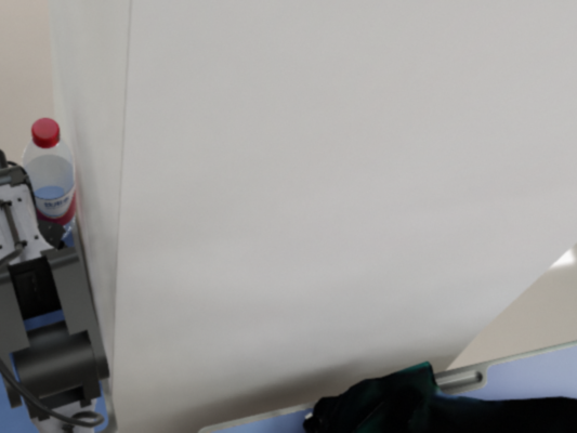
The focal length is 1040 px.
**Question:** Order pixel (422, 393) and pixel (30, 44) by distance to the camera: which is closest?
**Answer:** pixel (422, 393)

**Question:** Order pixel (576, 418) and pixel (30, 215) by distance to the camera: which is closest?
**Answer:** pixel (30, 215)

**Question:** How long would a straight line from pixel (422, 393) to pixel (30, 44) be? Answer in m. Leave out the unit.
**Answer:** 1.52

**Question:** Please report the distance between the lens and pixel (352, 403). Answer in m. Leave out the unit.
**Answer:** 1.27

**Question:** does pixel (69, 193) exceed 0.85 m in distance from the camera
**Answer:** yep

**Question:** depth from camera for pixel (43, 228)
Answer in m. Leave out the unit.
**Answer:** 1.27

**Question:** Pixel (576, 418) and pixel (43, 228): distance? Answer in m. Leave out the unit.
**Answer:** 0.73

